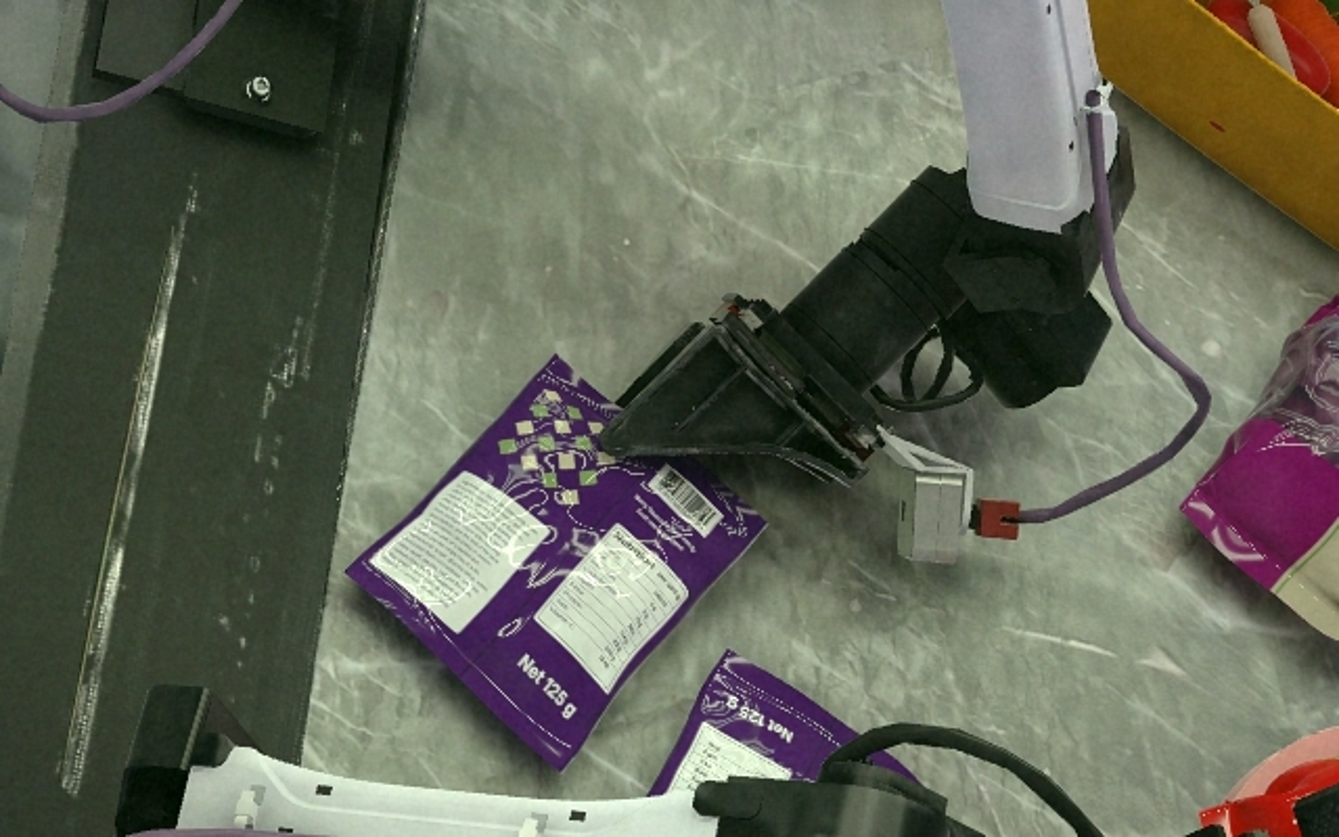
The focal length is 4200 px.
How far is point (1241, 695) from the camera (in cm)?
207.6
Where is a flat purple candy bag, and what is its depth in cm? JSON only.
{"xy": [519, 593], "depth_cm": 192.5}
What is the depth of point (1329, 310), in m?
2.148
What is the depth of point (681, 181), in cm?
207.4
